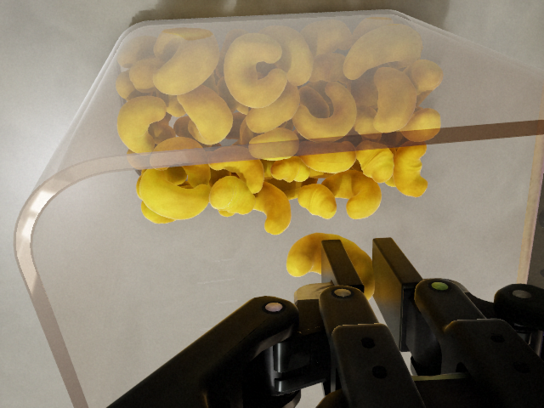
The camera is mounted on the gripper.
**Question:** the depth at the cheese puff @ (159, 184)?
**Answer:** about 0.208 m

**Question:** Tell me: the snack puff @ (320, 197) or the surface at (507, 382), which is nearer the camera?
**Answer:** the surface at (507, 382)

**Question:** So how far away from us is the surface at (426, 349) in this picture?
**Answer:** about 0.124 m

